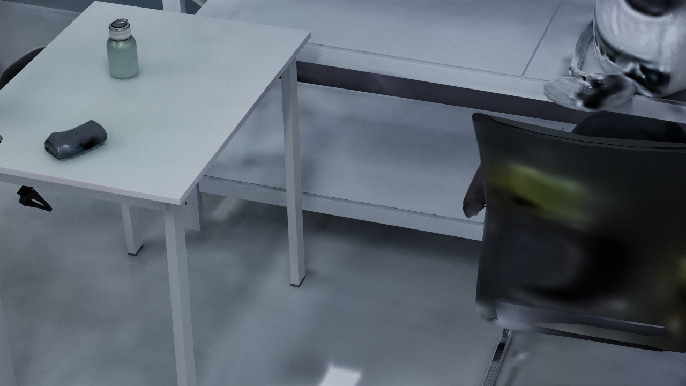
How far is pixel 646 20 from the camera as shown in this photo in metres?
3.939

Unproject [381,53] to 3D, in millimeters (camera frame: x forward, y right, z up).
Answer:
(4187, 99, 361)

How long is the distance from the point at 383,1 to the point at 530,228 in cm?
109.6

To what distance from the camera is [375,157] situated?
4.660 meters

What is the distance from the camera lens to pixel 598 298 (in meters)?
3.551

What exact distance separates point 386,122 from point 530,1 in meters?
0.643

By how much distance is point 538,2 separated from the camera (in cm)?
441.2

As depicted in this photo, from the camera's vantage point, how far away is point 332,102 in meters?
4.937

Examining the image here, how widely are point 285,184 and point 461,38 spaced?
2.230 feet

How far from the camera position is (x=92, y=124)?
11.888ft

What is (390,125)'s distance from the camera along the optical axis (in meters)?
4.809

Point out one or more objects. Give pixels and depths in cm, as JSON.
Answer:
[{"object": "black office chair", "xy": [593, 225], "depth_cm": 347.8}, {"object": "green metal bottle", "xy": [125, 65], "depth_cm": 386.1}]

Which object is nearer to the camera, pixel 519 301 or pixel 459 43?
pixel 519 301

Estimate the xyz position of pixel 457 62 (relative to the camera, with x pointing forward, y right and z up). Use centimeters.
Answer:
(414.3, 29.3, 33.5)

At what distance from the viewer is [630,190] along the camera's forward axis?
333.4 centimetres

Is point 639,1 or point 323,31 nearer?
point 639,1

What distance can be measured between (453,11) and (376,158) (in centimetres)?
52.2

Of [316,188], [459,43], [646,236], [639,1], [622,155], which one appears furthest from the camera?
[316,188]
